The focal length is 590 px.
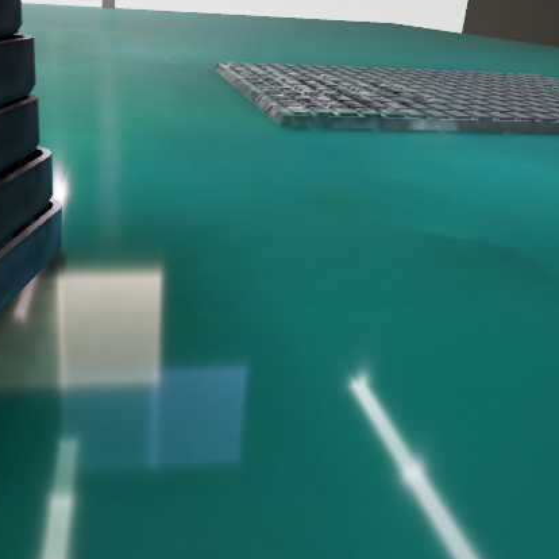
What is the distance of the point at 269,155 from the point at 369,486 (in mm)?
169

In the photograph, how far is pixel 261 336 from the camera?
4.54 inches

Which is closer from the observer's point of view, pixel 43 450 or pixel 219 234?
pixel 43 450

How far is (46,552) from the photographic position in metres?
0.070

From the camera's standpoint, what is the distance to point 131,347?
10.7cm

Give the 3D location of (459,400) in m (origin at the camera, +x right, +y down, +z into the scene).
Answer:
(0.029, 0.019, 0.105)

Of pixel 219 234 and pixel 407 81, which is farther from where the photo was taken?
pixel 407 81

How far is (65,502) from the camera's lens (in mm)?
76

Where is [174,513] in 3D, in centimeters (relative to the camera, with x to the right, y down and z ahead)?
(-1.3, 2.9, 7.7)

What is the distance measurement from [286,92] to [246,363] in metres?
0.266

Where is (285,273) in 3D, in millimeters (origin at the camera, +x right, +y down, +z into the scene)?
(1, -2, 141)

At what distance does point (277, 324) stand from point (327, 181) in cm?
10.2

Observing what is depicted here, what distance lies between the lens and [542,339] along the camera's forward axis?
126 millimetres

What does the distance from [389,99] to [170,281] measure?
263 mm

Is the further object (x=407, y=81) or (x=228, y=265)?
(x=407, y=81)

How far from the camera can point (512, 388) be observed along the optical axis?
0.361ft

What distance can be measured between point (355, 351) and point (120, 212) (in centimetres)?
8.4

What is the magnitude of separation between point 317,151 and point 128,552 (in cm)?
19.8

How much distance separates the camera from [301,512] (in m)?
0.080

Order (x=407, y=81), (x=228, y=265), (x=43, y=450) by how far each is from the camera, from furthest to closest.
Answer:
1. (x=407, y=81)
2. (x=228, y=265)
3. (x=43, y=450)

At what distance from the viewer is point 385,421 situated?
9.8 cm

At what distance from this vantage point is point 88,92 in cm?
33.0

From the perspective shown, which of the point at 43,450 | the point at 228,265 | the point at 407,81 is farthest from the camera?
the point at 407,81
